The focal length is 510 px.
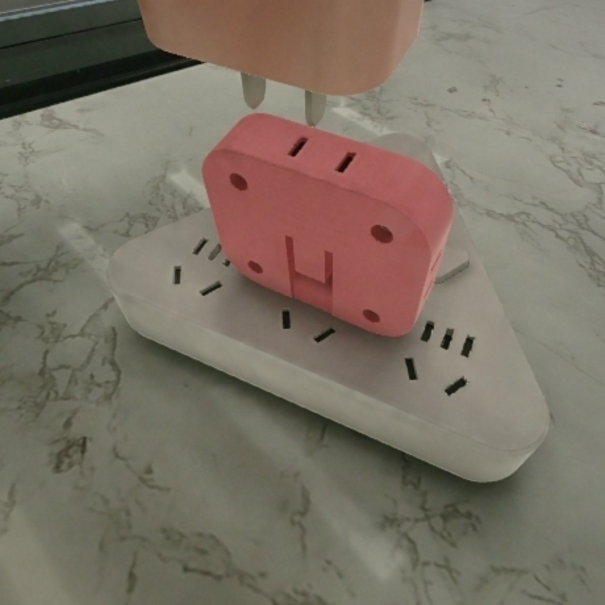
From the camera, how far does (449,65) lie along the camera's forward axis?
400mm

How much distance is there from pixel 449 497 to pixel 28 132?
294 millimetres

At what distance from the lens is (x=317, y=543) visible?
148 mm

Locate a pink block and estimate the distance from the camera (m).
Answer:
(362, 212), 0.117 m

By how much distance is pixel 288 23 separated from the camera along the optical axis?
2.63 inches

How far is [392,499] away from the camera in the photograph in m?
0.159

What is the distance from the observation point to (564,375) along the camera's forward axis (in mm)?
196

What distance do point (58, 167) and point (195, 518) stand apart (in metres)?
0.208

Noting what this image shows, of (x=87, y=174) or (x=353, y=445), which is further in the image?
(x=87, y=174)

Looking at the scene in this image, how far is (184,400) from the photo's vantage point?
0.585 ft

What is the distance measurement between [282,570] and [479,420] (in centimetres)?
6.9

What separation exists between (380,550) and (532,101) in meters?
0.333

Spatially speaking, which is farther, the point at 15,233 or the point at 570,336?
the point at 15,233

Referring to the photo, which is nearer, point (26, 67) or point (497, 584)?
point (497, 584)

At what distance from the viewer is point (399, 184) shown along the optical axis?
0.114 meters

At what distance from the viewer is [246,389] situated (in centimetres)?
18.3

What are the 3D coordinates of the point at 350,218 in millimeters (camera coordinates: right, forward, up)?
(11, 121, 20)

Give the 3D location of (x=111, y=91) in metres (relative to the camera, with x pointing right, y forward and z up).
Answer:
(-0.127, 0.337, 0.140)
